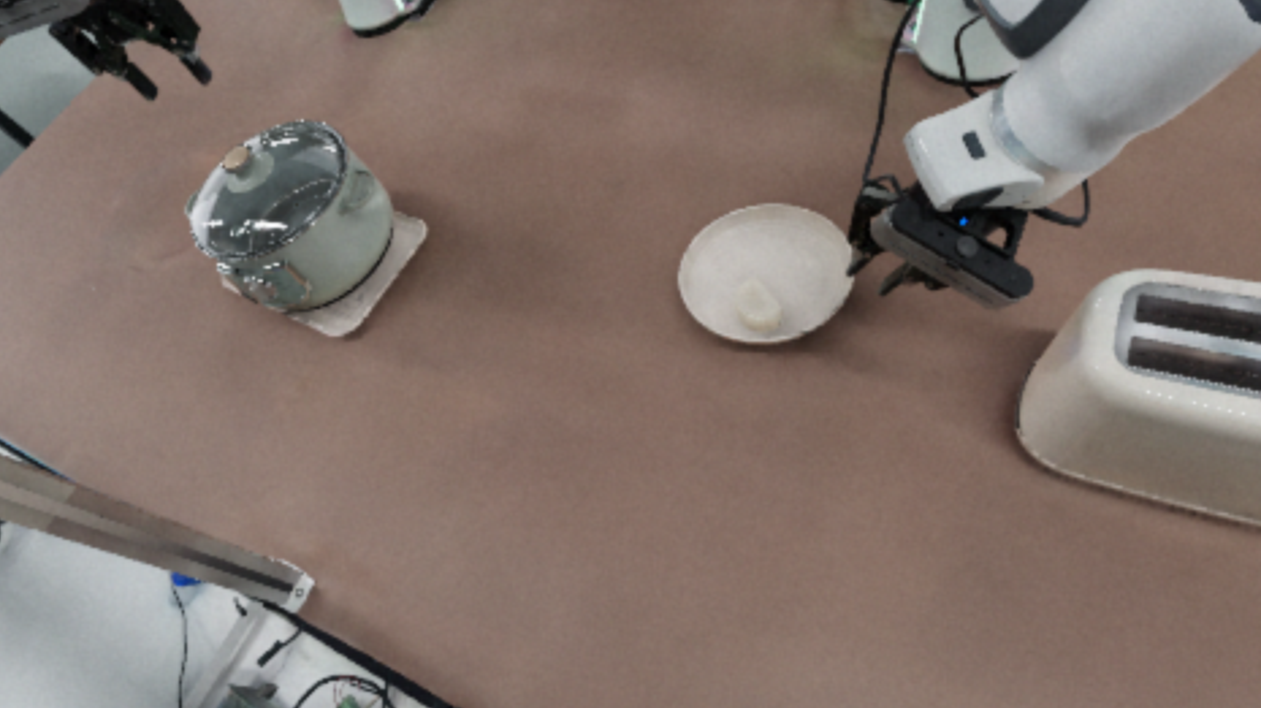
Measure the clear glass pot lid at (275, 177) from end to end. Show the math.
Physical size ≈ 22.3 cm
Endpoints: (204, 249), (323, 130)
Apparent size = √((323 - 204)² + (249 - 130)²) = 168 px
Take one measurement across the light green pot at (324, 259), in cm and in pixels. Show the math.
Physical size ≈ 24.6 cm
Endpoints: (244, 295), (365, 165)
Apparent size = √((365 - 244)² + (295 - 165)²) = 178 px
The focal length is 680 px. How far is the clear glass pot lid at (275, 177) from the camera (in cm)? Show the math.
Distance = focal length × physical size / apparent size = 680 × 22.3 / 168 = 90.3 cm
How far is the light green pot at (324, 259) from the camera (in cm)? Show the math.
Distance = focal length × physical size / apparent size = 680 × 24.6 / 178 = 94.0 cm
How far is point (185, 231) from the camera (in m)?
1.166
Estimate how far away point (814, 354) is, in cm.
75.4
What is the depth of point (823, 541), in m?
0.660
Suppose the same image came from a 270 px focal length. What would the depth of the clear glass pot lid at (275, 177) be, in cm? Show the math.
Distance = focal length × physical size / apparent size = 270 × 22.3 / 168 = 35.8 cm
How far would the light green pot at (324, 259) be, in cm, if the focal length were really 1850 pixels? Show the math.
Distance = focal length × physical size / apparent size = 1850 × 24.6 / 178 = 255.7 cm
